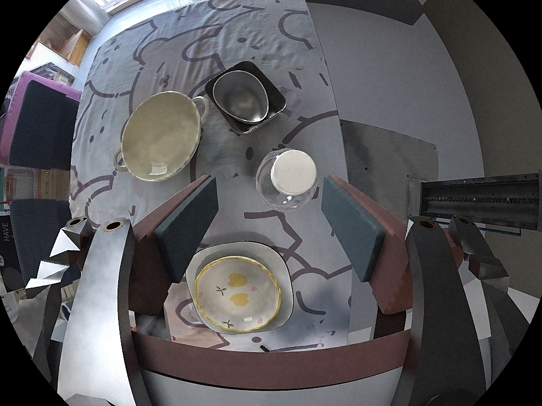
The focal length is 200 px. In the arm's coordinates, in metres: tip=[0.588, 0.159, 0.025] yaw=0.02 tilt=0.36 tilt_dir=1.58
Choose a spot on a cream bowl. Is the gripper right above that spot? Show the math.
Cream bowl: at (150, 135)
Going straight down, the gripper lands at: (269, 193)
Error right in the image ≈ -0.243 m
Error up in the image ≈ 0.127 m
Image right, in the arm's axes = (cos(yaw), sin(yaw)) = (cos(0.02), sin(0.02)) = (1.000, 0.020)
Image up, in the arm's axes = (-sin(yaw), cos(yaw)) = (-0.020, 1.000)
Move = error right · image right + error up · image up = -0.243 · (1.000, 0.020) + 0.127 · (-0.020, 1.000) = (-0.246, 0.122) m
Goal = tip + move = (0.588, 0.159) + (-0.246, 0.122) = (0.342, 0.281) m
Distance to move = √((-0.246)² + 0.122²) = 0.275 m
Lined up (within 0.02 m)? 0.275 ≥ 0.02, so no
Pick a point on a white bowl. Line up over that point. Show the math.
White bowl: at (223, 295)
Going straight down, the gripper lands at: (269, 193)
Error right in the image ≈ -0.086 m
Error up in the image ≈ -0.185 m
Image right, in the arm's axes = (cos(yaw), sin(yaw)) = (cos(0.02), sin(0.02)) = (1.000, 0.020)
Image up, in the arm's axes = (-sin(yaw), cos(yaw)) = (-0.020, 1.000)
Move = error right · image right + error up · image up = -0.086 · (1.000, 0.020) + (-0.185) · (-0.020, 1.000) = (-0.082, -0.187) m
Goal = tip + move = (0.588, 0.159) + (-0.082, -0.187) = (0.506, -0.028) m
Distance to move = √((-0.082)² + (-0.187)²) = 0.204 m
Lined up to begin with (within 0.02 m)? 0.204 ≥ 0.02, so no
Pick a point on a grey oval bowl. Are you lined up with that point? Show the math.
Grey oval bowl: at (232, 88)
Going straight down, the gripper lands at: (269, 193)
Error right in the image ≈ -0.072 m
Error up in the image ≈ 0.209 m
Image right, in the arm's axes = (cos(yaw), sin(yaw)) = (cos(0.02), sin(0.02)) = (1.000, 0.020)
Image up, in the arm's axes = (-sin(yaw), cos(yaw)) = (-0.020, 1.000)
Move = error right · image right + error up · image up = -0.072 · (1.000, 0.020) + 0.209 · (-0.020, 1.000) = (-0.076, 0.208) m
Goal = tip + move = (0.588, 0.159) + (-0.076, 0.208) = (0.512, 0.367) m
Distance to move = √((-0.076)² + 0.208²) = 0.221 m
Lined up (within 0.02 m)? 0.221 ≥ 0.02, so no
